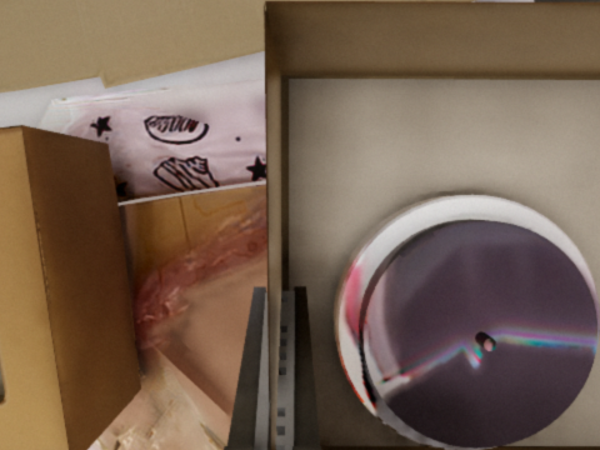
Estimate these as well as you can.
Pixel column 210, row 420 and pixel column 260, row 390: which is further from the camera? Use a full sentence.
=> Out of pixel column 210, row 420 and pixel column 260, row 390, the one further from the camera is pixel column 210, row 420.
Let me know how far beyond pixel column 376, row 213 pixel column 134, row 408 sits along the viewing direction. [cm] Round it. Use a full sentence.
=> In this image, pixel column 134, row 408 is behind pixel column 376, row 213 by roughly 13 cm.
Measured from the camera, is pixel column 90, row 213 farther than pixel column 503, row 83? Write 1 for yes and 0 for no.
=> 1
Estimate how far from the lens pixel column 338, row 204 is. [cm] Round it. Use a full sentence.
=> The range from the camera to pixel column 338, row 204 is 15 cm.
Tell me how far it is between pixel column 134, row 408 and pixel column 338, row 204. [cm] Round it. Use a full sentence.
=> Pixel column 134, row 408 and pixel column 338, row 204 are 23 cm apart.
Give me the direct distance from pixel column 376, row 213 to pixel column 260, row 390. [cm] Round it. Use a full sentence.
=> In the real scene, pixel column 376, row 213 and pixel column 260, row 390 are separated by 8 cm, point to point.
